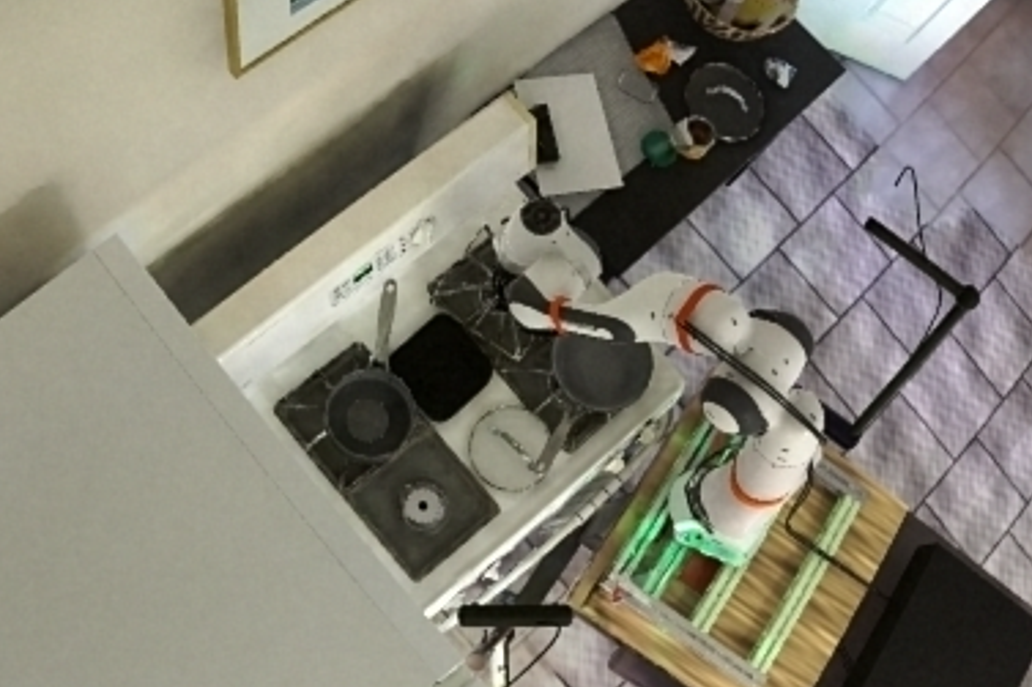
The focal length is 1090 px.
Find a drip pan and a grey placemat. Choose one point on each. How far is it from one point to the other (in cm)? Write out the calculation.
Drip pan: at (370, 491), depth ≈ 208.1 cm
Grey placemat: at (595, 53), depth ≈ 257.7 cm
Offset across the image ≈ 110.4 cm
Depth offset = 257.7 - 208.1 = 49.6 cm
Total distance = √(offset across the image² + depth offset²) = √(110.4² + 49.6²) = 121.0 cm
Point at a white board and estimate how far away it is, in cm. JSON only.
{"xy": [565, 105], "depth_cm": 251.9}
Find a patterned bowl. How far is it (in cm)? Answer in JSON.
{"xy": [776, 4], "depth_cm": 257.7}
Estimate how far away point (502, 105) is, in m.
2.016
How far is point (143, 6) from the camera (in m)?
1.203
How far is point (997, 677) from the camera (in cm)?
209.3
